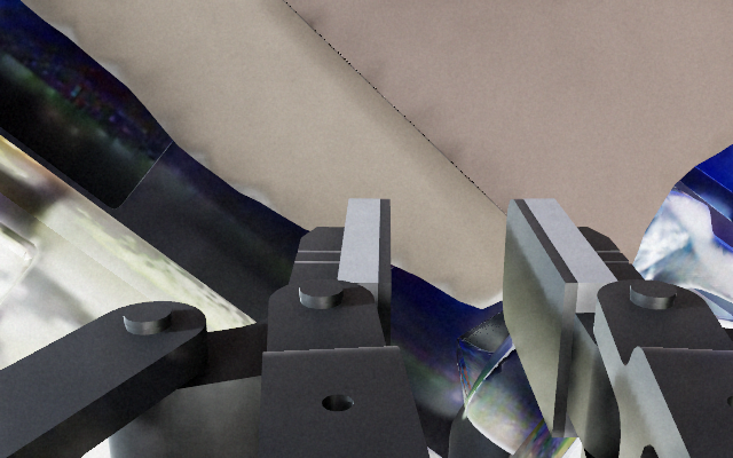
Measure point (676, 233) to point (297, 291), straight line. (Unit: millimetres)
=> roughly 704 mm
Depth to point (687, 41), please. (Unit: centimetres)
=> About 31.0 cm.
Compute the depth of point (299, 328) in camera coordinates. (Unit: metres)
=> Looks like 0.089 m.
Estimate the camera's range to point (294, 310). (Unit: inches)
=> Its depth is about 3.7 in.
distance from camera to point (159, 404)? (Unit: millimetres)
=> I'd say 87 mm.
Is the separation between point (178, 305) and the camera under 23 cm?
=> Yes.
